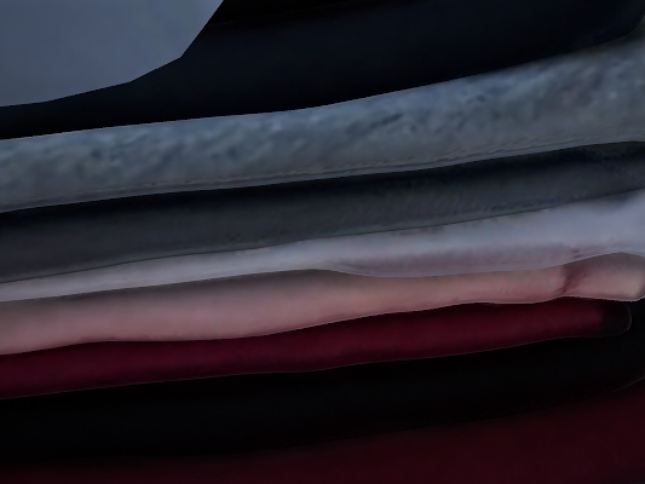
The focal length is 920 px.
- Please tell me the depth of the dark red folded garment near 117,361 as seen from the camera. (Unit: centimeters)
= 19.9
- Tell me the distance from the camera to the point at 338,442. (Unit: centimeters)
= 21.8
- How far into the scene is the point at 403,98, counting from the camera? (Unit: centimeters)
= 18.3
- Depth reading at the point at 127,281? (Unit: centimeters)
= 19.0
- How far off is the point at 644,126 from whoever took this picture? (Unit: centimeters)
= 20.8
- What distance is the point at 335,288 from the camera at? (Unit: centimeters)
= 20.8
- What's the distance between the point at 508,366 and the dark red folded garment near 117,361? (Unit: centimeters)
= 9.7
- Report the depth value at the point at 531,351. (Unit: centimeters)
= 23.6
